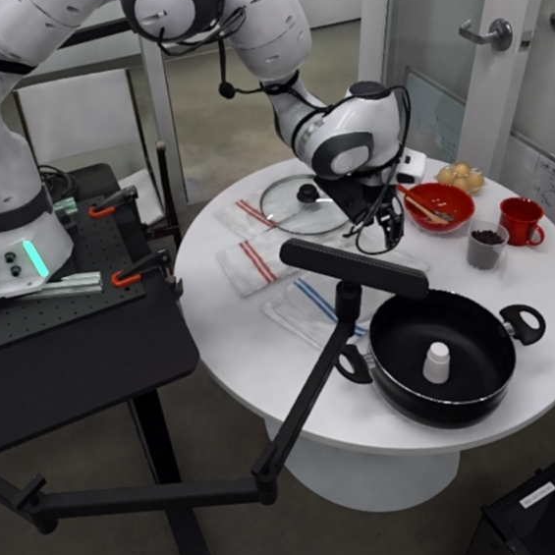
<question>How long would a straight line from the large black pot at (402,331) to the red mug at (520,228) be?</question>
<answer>approx. 1.3 feet</answer>
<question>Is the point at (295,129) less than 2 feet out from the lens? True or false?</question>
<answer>false</answer>
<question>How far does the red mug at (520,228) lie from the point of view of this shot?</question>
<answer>approx. 4.3 feet</answer>
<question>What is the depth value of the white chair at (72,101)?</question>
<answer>approx. 6.7 feet</answer>
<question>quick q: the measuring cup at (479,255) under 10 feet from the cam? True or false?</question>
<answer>true</answer>
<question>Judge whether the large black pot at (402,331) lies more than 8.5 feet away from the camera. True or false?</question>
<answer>false</answer>
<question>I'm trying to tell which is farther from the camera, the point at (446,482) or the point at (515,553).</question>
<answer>the point at (446,482)</answer>
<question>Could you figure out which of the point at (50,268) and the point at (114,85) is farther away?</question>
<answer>the point at (114,85)</answer>
